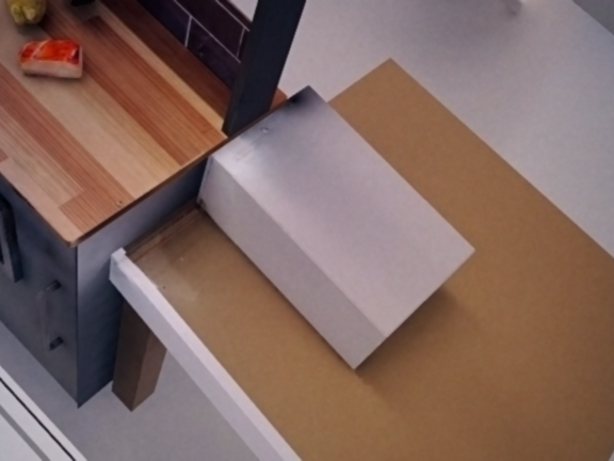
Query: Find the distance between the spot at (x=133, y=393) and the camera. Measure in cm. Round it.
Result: 112 cm
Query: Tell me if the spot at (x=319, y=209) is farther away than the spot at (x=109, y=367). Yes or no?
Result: no
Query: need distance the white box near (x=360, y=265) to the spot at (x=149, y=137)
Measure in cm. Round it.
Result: 25 cm
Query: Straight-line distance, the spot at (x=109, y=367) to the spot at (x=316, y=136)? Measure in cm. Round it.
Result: 56 cm
